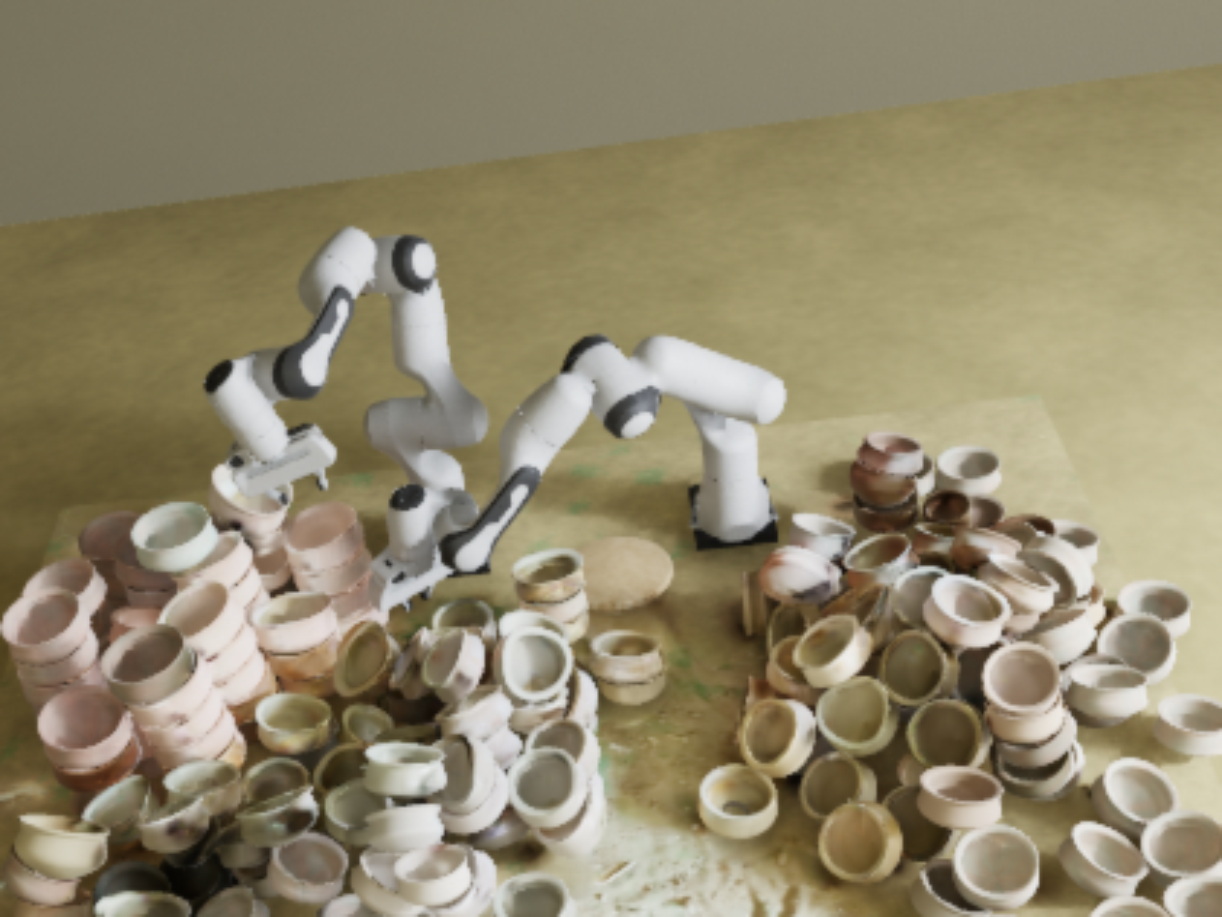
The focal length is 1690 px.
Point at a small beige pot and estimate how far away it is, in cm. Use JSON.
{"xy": [622, 648], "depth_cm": 325.4}
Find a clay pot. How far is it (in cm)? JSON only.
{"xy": [1020, 668], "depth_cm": 278.4}
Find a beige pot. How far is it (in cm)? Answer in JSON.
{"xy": [767, 729], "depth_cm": 299.6}
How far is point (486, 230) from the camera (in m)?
4.892
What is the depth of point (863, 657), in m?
2.892
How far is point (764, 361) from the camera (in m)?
4.124
